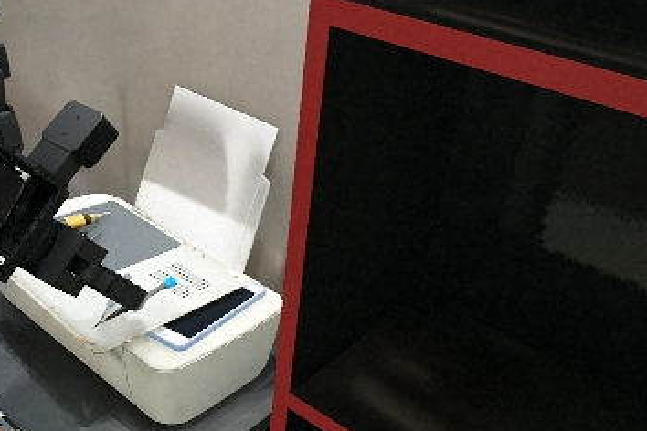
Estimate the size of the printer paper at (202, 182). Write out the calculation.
Physical span: about 20.5 cm
Opposite edges: (184, 239), (226, 107)
Span in the image = sqrt((226 - 184)^2 + (239 - 107)^2) = 139 px
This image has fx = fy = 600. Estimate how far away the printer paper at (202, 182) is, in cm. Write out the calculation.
Depth = focal length * physical span / span in the image = 600 * 20.5 / 139 = 88.5 cm
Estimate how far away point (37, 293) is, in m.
0.752
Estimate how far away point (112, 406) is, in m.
0.766
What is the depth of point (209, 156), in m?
0.878
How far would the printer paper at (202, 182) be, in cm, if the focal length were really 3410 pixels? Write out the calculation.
Depth = focal length * physical span / span in the image = 3410 * 20.5 / 139 = 502.9 cm
